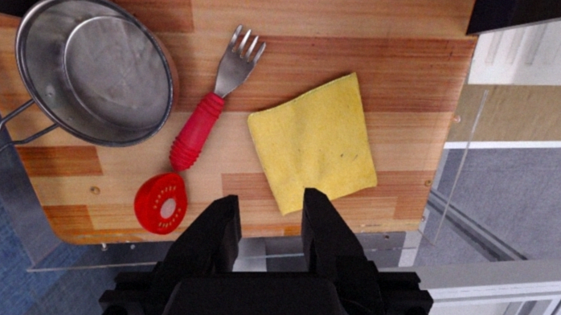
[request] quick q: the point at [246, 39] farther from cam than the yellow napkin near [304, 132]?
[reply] No
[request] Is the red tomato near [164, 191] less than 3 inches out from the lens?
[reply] No
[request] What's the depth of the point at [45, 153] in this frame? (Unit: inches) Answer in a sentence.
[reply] The distance from the camera to the point at [45, 153] is 7.7 inches.
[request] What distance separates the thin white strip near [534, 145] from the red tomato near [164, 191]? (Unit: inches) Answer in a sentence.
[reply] The real-world distance between the thin white strip near [534, 145] and the red tomato near [164, 191] is approximately 21.8 inches.
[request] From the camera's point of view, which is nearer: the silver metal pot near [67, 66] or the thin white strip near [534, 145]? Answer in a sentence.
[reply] Looking at the silver metal pot near [67, 66] and the thin white strip near [534, 145], what sits nearer the lens is the silver metal pot.
